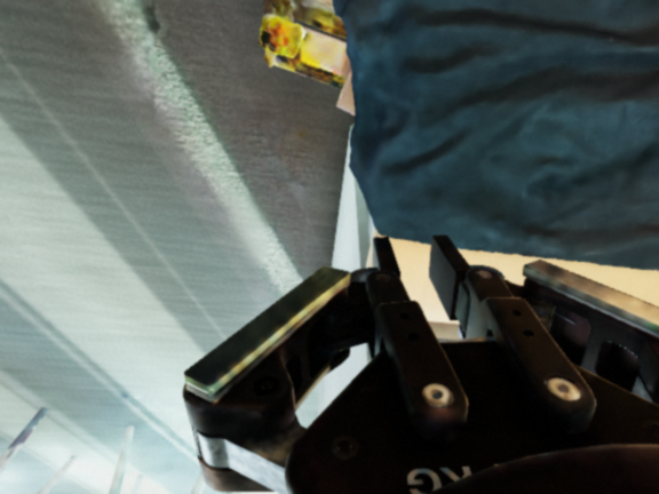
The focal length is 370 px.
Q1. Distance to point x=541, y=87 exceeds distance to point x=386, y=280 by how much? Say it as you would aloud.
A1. one hundred one millimetres

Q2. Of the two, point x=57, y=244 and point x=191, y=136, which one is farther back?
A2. point x=57, y=244

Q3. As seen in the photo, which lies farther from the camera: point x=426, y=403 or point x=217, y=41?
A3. point x=217, y=41

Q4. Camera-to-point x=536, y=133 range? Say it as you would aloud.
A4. two hundred forty-one millimetres

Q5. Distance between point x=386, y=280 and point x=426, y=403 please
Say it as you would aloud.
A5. fifty-seven millimetres

